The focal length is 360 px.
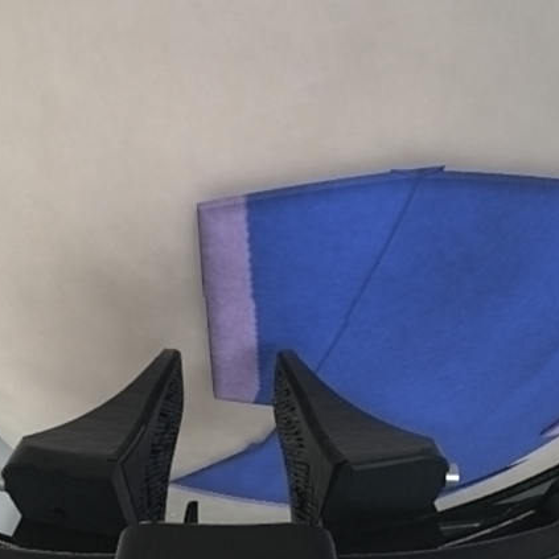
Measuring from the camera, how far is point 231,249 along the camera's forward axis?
0.105 m

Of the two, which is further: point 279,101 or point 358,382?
point 358,382

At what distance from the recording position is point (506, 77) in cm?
6.7

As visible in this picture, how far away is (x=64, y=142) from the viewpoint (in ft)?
0.281

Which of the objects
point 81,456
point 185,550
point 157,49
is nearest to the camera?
point 185,550

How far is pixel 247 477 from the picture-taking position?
29.4cm

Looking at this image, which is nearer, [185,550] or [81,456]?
[185,550]

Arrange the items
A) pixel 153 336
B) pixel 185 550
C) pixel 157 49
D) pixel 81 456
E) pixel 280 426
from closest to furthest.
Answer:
pixel 185 550 < pixel 81 456 < pixel 157 49 < pixel 280 426 < pixel 153 336

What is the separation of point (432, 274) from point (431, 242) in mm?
13

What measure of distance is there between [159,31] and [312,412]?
9.5 cm

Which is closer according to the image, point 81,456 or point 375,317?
point 81,456

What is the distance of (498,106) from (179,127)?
0.269 ft

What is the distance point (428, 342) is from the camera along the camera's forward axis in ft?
0.433

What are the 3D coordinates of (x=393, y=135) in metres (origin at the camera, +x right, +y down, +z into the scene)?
(0.029, -0.035, 0.082)

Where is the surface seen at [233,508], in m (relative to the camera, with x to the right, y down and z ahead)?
(-0.060, 0.347, 0.472)

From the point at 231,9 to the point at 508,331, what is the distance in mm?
142

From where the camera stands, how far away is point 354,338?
13.2cm

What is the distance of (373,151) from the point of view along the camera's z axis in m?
0.086

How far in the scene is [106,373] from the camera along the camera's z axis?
0.182m

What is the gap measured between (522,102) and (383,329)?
0.087 meters

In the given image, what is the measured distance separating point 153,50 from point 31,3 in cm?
3.8

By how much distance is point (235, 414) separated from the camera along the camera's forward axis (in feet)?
0.658

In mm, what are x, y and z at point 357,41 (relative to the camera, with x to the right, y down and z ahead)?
(19, -51, 67)
